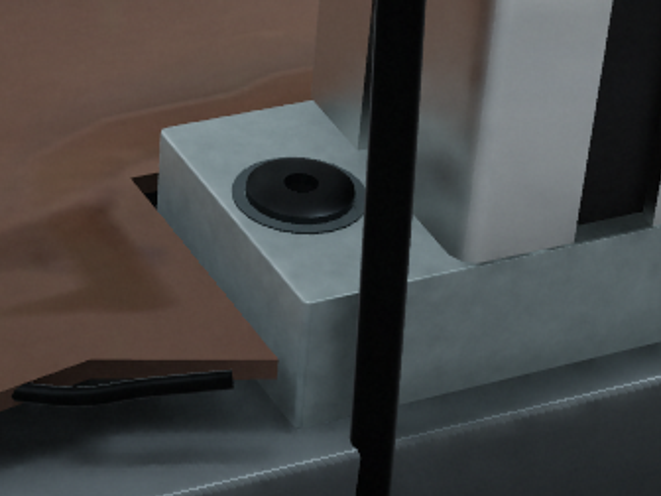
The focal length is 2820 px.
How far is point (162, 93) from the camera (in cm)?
34.9
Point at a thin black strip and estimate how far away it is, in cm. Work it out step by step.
Position in the image: (67, 400)
Endpoints: (11, 398), (234, 383)
Span in the image = √((234 - 11)² + (398 - 383)²) = 224 px
True span ≈ 2.4 cm
Depth = focal length × true span / span in the image = 2820 × 2.4 / 224 = 30.2 cm
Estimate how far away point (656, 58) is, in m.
0.310
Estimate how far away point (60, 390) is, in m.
0.300
